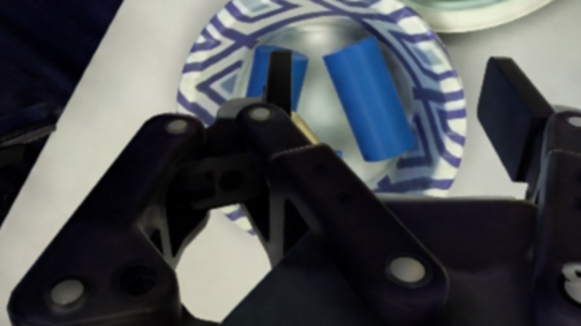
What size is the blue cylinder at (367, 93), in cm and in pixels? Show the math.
Actual size ≈ 6.1 cm
Edges: (347, 44), (393, 157)
Size in the image = √((393 - 347)² + (157 - 44)²) = 122 px
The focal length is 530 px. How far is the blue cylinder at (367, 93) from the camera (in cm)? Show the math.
Depth = focal length × actual size / size in the image = 530 × 6.1 / 122 = 26.5 cm
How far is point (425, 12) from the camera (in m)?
0.26
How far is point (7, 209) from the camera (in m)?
1.22
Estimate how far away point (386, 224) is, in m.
0.08
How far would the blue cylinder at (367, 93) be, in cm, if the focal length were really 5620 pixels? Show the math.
Depth = focal length × actual size / size in the image = 5620 × 6.1 / 122 = 281.0 cm
